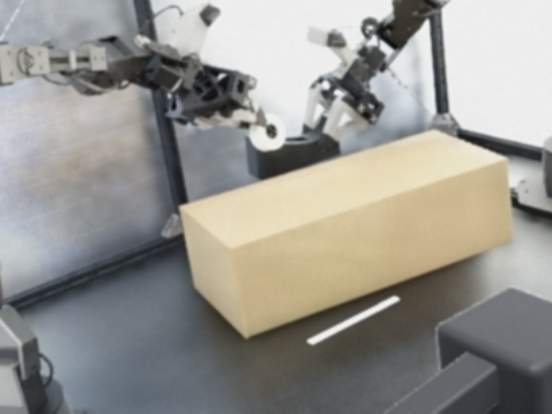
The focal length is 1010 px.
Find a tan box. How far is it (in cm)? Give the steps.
Position in the image: (317, 233)
Endpoints: (193, 278), (508, 183)
Apparent size = sqrt((508 - 193)^2 + (278 - 183)^2) = 329 px
Physical size: about 45.9 cm
Distance = focal length * physical size / apparent size = 1010 * 45.9 / 329 = 140.9 cm
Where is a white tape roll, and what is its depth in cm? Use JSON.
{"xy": [277, 134], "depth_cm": 143.1}
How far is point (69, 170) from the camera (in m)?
1.507
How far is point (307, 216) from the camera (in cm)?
130.8
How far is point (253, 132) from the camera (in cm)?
141.6
